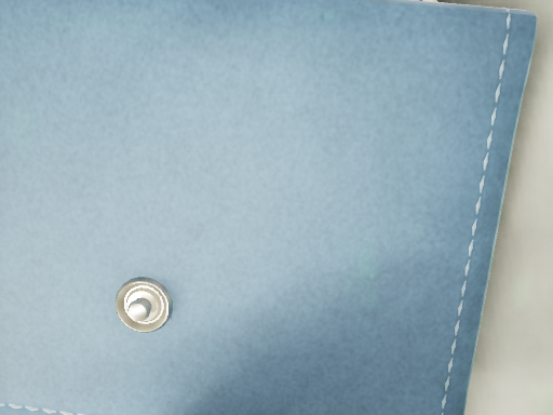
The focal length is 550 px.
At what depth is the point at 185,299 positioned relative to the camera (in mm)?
87

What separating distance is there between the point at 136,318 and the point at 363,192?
0.039m

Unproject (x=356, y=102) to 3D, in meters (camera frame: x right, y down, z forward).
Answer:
(0.012, -0.015, 0.079)

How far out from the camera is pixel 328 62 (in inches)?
3.08

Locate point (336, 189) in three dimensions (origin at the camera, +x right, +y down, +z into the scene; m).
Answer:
(0.009, -0.003, 0.082)

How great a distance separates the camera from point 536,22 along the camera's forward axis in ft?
0.250

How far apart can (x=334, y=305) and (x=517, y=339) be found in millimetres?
41

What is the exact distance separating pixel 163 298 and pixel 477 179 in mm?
51

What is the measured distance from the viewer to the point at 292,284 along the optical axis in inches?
3.35

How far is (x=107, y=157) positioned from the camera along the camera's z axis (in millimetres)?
83

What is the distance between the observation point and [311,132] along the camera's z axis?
0.080 m

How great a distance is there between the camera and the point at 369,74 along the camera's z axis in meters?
0.078

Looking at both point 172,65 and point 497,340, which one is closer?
point 172,65

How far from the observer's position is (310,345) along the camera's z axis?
8.7 cm

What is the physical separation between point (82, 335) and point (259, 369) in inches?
1.15

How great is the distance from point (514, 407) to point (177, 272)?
7.0 centimetres

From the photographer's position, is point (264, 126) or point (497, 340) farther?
point (497, 340)

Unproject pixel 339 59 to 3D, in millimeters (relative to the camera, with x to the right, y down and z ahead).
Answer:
(9, -21, 78)

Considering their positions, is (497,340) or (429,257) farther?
(497,340)

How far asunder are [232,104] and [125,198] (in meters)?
0.022

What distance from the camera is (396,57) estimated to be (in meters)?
0.078
